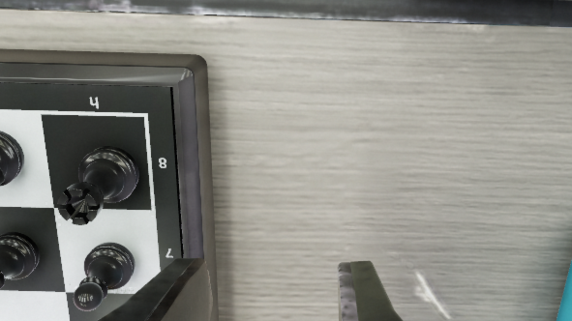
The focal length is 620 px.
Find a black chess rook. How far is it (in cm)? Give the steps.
Pixel: (115, 178)
Endpoints: (80, 162), (108, 203)
Apparent size = √((108 - 80)² + (203 - 162)²) = 50 px
Actual size ≈ 1.5 cm
Depth = focal length × actual size / apparent size = 620 × 1.5 / 50 = 18.6 cm
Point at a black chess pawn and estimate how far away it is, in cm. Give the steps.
Pixel: (113, 275)
Endpoints: (73, 302), (127, 248)
Apparent size = √((127 - 73)² + (302 - 248)²) = 76 px
Actual size ≈ 2.5 cm
Depth = focal length × actual size / apparent size = 620 × 2.5 / 76 = 20.4 cm
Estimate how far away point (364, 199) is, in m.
0.217
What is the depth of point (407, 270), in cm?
22.6
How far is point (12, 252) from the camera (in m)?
0.197
